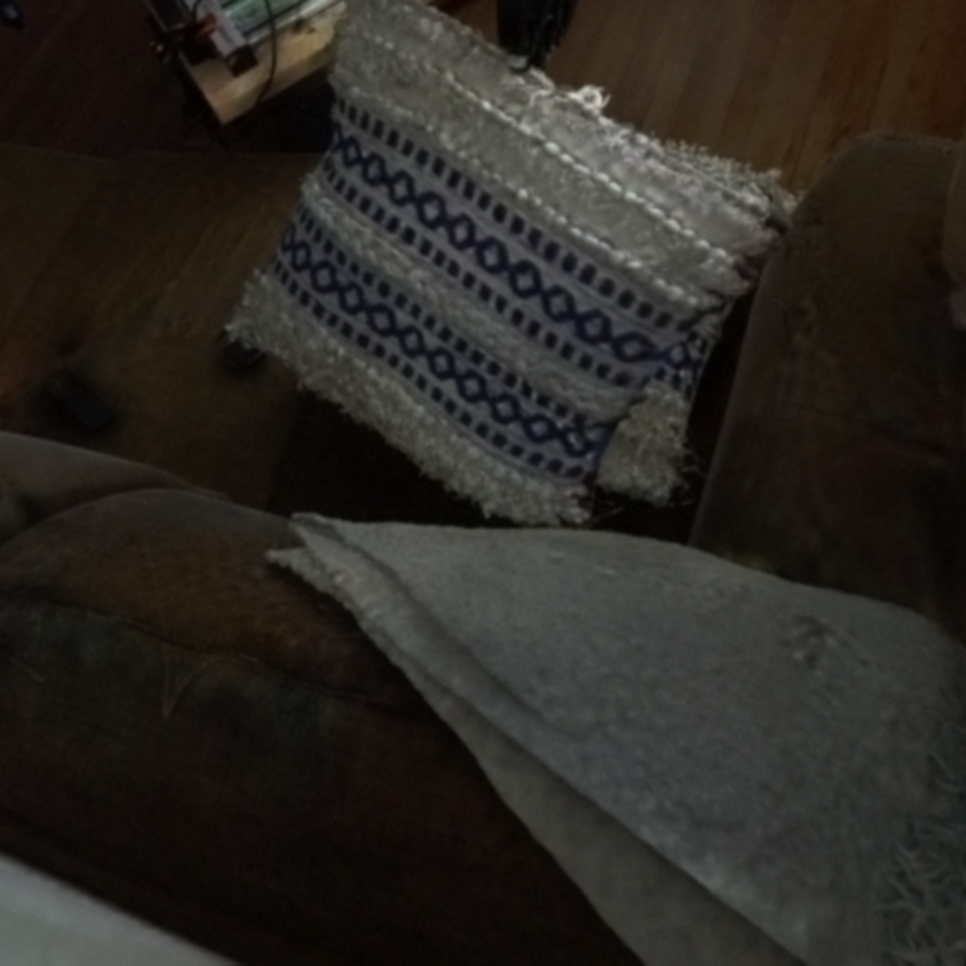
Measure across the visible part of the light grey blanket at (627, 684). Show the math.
Physical size ≈ 29.5 cm
Edge pixels: (613, 930), (637, 536)
Size in the image = √((637 − 613)² + (930 − 536)²) = 395 px
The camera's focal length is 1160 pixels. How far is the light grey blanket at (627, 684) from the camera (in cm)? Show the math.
Distance = focal length × physical size / size in the image = 1160 × 29.5 / 395 = 86.6 cm
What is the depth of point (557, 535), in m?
0.96
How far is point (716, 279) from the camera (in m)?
1.10
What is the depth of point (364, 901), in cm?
86.8
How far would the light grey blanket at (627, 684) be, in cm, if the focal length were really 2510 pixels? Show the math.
Distance = focal length × physical size / size in the image = 2510 × 29.5 / 395 = 187.5 cm
